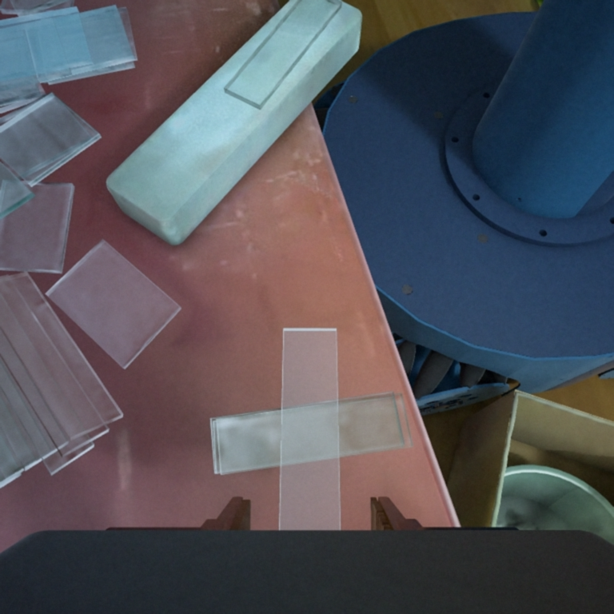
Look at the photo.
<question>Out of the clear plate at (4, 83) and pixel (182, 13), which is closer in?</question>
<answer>The clear plate at (4, 83).</answer>
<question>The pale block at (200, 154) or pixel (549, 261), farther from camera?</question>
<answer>Pixel (549, 261).</answer>
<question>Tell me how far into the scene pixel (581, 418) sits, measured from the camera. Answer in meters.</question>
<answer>~0.55 m.</answer>
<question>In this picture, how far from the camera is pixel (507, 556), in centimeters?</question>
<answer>~10 cm.</answer>
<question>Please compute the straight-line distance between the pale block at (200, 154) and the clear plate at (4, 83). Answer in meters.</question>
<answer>~0.14 m.</answer>
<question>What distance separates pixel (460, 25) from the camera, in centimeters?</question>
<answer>~71 cm.</answer>
